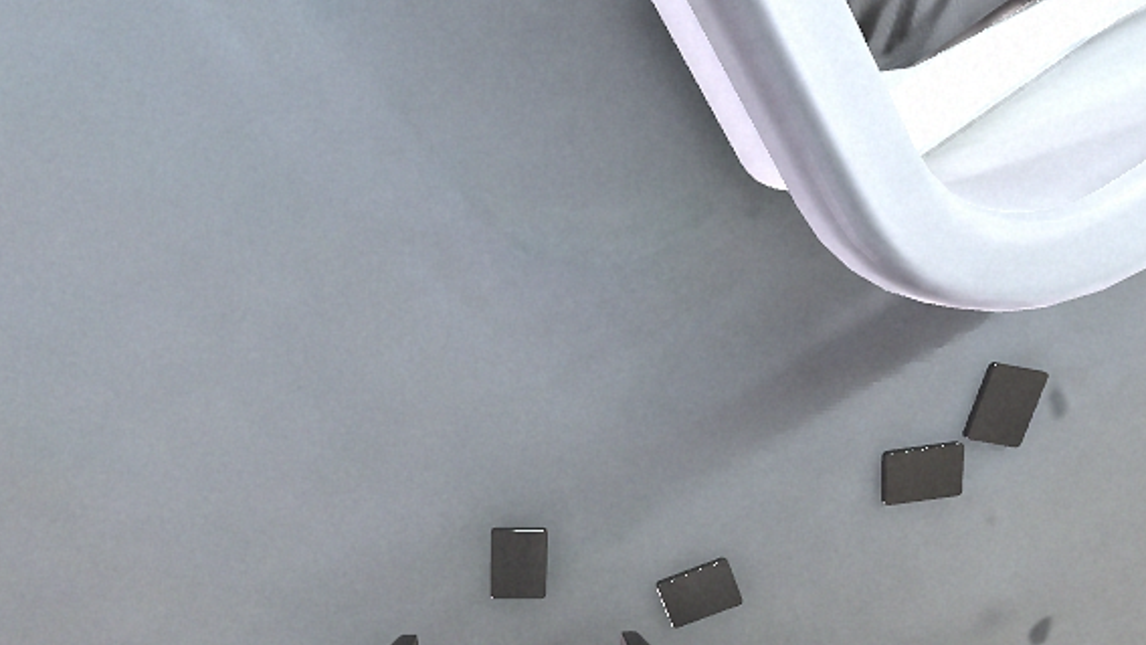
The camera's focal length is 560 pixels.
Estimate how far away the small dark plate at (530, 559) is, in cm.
13.0
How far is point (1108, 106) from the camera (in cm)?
7.2
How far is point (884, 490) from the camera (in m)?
0.132
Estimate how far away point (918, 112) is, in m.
0.093
